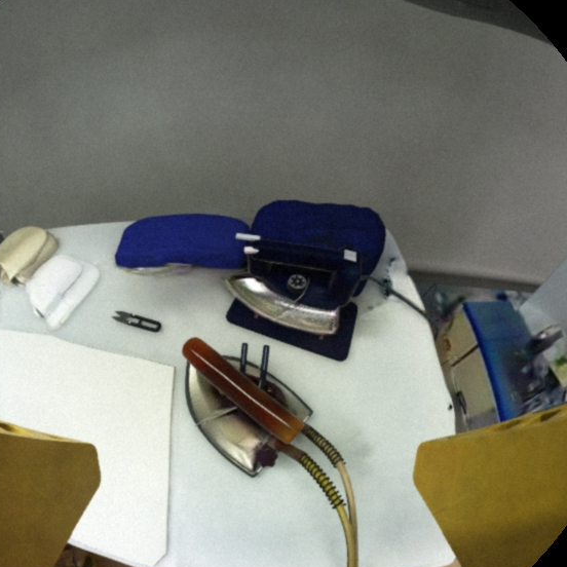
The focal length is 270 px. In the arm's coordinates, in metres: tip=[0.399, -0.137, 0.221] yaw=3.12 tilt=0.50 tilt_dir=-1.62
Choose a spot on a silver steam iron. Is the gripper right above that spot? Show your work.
Silver steam iron: at (236, 386)
Where the gripper would land: (251, 467)
Offset right in the image ≈ -0.016 m
Offset up in the image ≈ 0.086 m
Image right, in the arm's axes = (cos(yaw), sin(yaw)) = (cos(3.12), sin(3.12)) = (-1.000, 0.022)
Image up, in the arm's axes = (-sin(yaw), cos(yaw)) = (-0.022, -1.000)
Move = offset right * image right + offset up * image up = -0.016 * (-1.000, 0.022) + 0.086 * (-0.022, -1.000) = (0.014, -0.086) m
Target = tip + move = (0.399, -0.137) + (0.014, -0.086) = (0.413, -0.223) m
Length of the move = sqrt(0.014^2 + (-0.086)^2) = 0.087 m
Lined up (within 0.02 m)? 0.087 >= 0.02, so no
